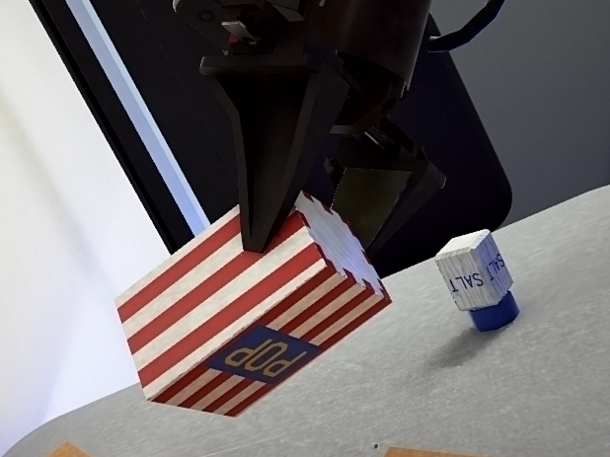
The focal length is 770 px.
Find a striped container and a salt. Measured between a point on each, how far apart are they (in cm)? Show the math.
Striped container: pixel (274, 314), depth ≈ 31.8 cm
Salt: pixel (487, 286), depth ≈ 57.1 cm
Difference across the image ≈ 15.4 cm
Depth difference = 57.1 - 31.8 = 25.3 cm
Distance = sqrt(difference across the image^2 + depth difference^2) = sqrt(15.4^2 + 25.3^2) = 29.6 cm
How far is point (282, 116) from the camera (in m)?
0.323
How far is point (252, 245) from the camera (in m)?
0.322
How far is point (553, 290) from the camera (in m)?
0.602
